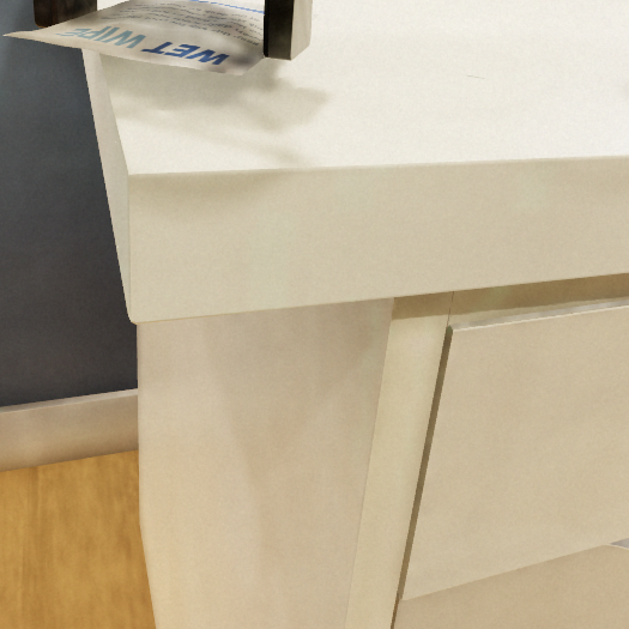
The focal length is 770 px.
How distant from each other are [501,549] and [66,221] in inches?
31.47

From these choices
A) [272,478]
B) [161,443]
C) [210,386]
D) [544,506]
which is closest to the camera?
[544,506]

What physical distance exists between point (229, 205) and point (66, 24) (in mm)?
79

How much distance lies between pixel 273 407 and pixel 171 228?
174mm

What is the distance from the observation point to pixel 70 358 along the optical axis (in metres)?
1.057

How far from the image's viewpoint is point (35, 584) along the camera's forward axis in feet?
3.175

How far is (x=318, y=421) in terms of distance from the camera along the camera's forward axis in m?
0.262

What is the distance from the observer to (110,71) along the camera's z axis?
0.644 feet

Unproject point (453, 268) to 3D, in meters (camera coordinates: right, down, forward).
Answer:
(0.032, -0.011, 0.179)

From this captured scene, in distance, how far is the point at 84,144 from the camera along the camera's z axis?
0.900 m

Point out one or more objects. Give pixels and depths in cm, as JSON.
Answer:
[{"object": "flat sachet", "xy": [213, 46], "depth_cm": 18.4}]

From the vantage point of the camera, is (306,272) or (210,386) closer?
(306,272)

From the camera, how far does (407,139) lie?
0.171 metres

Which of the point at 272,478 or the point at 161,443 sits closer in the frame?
the point at 272,478

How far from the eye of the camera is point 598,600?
0.308 metres

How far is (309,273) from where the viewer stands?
0.167m

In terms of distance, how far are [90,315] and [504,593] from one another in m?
0.834

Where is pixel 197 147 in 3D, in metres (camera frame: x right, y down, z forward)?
(-0.024, -0.034, 0.156)
